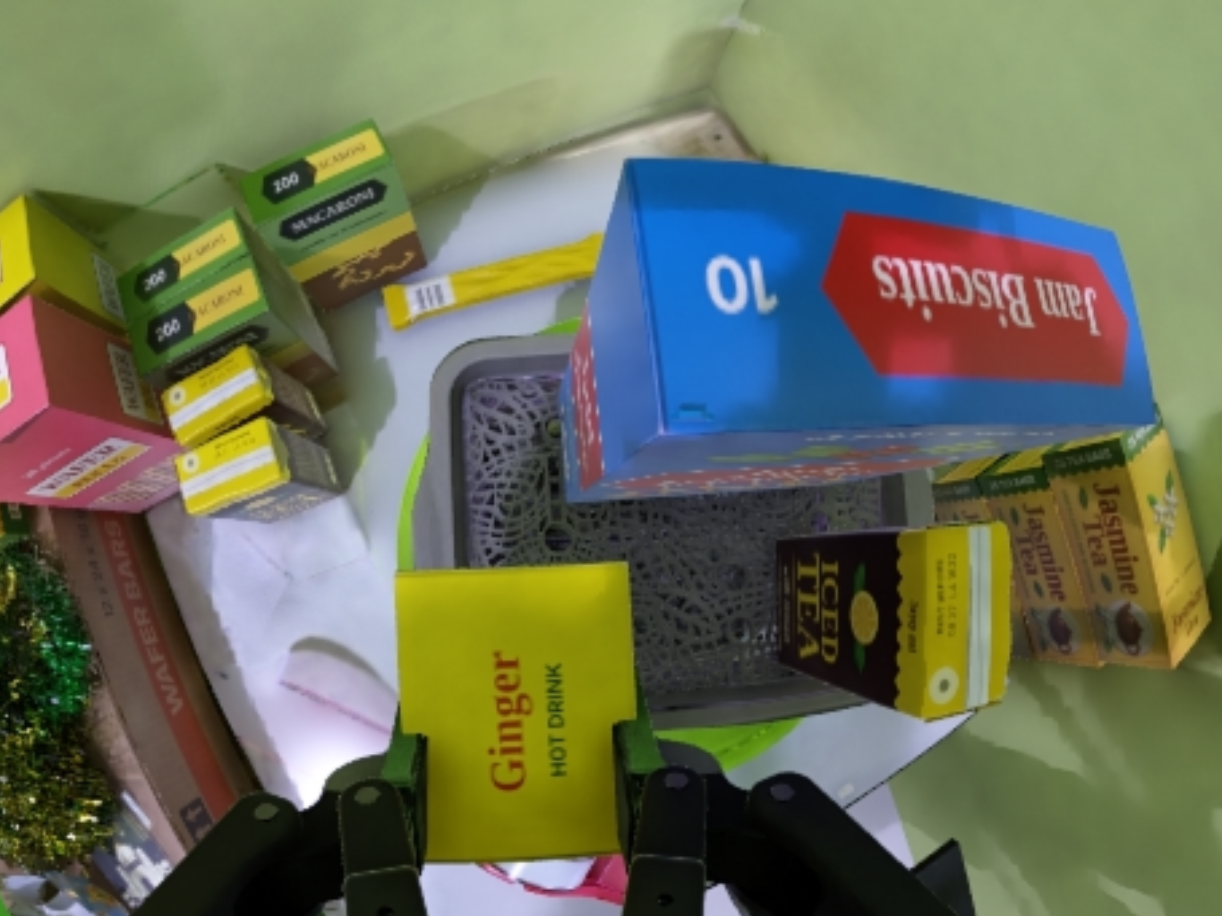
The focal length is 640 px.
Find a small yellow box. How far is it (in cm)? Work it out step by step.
Location: (541, 694)
Edge pixels: (400, 719), (636, 708)
Apparent size = √((636 − 400)² + (719 − 708)²) = 236 px
Physical size ≈ 4.9 cm
Distance from the camera = focal length × physical size / apparent size = 640 × 4.9 / 236 = 13.3 cm
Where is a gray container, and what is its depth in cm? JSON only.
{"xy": [441, 479], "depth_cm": 28.7}
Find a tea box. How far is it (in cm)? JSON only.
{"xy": [1089, 482], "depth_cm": 25.0}
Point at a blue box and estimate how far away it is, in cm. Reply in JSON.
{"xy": [914, 302], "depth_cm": 10.2}
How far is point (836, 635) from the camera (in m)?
0.230
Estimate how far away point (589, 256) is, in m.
0.452
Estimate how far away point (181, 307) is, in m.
0.323
